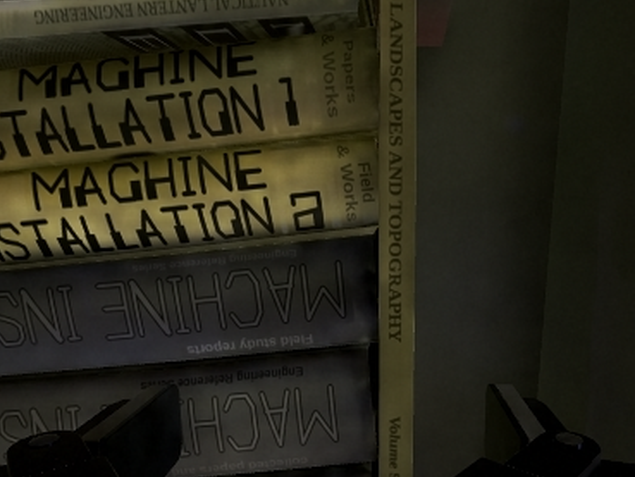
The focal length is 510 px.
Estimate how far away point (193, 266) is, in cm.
15.8
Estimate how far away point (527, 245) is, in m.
0.322
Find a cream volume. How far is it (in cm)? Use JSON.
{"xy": [253, 207], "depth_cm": 15.7}
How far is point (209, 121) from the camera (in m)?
0.150
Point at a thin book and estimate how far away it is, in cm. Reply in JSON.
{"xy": [394, 424], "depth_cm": 12.8}
